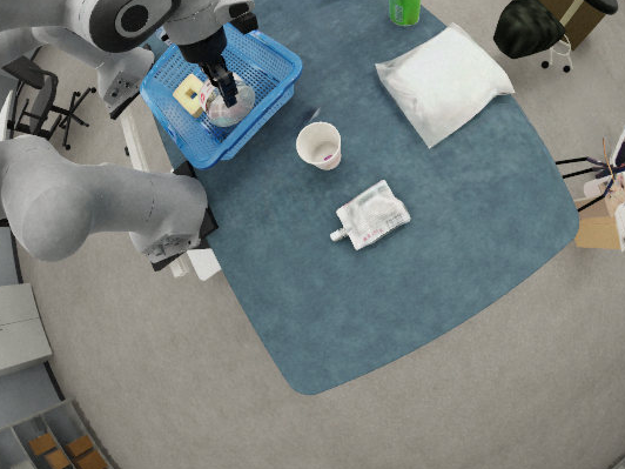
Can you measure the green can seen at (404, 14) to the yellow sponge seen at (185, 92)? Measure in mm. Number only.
517
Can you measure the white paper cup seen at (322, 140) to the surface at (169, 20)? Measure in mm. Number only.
322
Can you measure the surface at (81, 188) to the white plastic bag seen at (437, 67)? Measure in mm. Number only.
569
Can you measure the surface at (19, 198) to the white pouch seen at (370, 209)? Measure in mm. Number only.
483
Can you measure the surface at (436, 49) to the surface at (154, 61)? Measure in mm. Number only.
741
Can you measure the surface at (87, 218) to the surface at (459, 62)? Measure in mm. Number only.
616
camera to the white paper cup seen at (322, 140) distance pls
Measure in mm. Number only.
473
